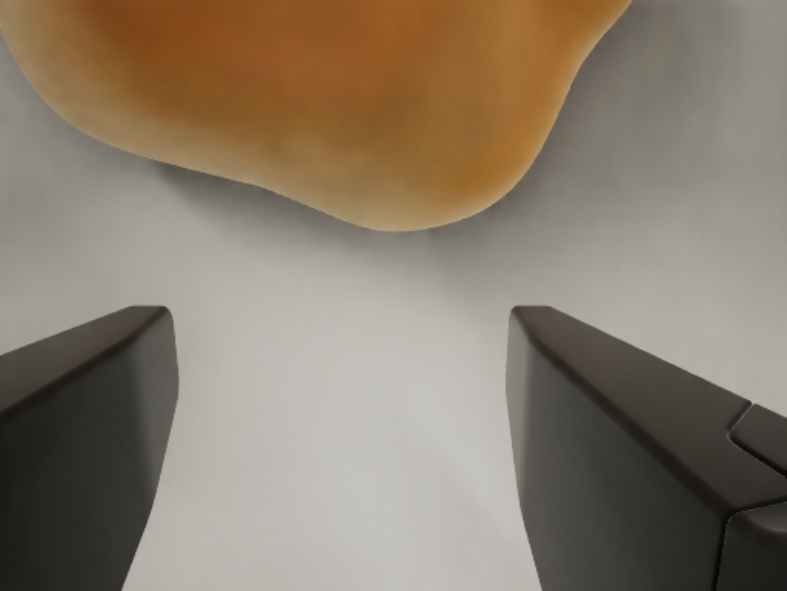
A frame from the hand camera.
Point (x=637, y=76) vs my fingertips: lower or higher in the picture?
Higher
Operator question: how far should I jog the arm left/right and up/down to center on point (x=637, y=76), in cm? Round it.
4 centimeters right, 2 centimeters up
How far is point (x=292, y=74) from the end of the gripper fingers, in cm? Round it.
Around 3 centimeters
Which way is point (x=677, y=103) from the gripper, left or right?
Right
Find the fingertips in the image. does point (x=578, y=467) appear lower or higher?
Lower
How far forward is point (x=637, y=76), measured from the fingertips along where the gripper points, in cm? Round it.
Around 6 centimeters
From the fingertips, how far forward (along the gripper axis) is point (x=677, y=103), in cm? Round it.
Around 6 centimeters
